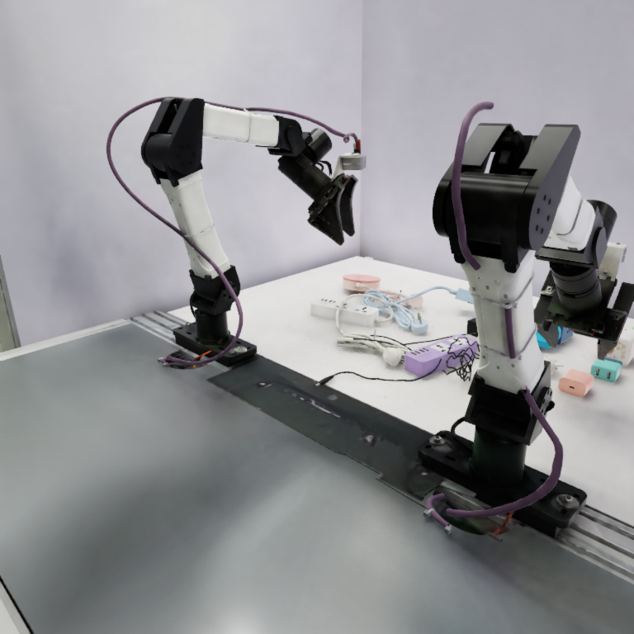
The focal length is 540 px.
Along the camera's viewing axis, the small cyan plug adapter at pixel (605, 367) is 37.3 inches out.
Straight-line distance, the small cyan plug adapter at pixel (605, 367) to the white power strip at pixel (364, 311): 19.2 inches.
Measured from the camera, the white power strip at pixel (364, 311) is 47.7 inches away.
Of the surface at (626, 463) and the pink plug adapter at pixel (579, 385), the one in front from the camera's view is the surface at (626, 463).
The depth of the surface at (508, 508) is 21.8 inches.
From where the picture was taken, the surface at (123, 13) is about 43.2 inches away.
